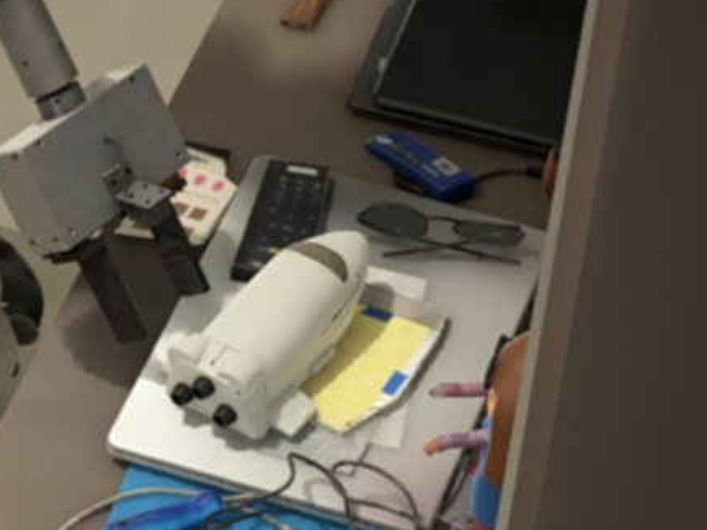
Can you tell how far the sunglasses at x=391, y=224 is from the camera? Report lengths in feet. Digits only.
11.8
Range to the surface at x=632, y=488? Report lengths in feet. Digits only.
10.5
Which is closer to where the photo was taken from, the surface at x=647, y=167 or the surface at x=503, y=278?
surface at x=647, y=167
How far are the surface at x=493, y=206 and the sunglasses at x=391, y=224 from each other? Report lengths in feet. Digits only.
0.4
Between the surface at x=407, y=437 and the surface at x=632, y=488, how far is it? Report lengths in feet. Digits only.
0.9
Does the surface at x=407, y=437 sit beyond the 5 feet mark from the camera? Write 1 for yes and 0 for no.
1
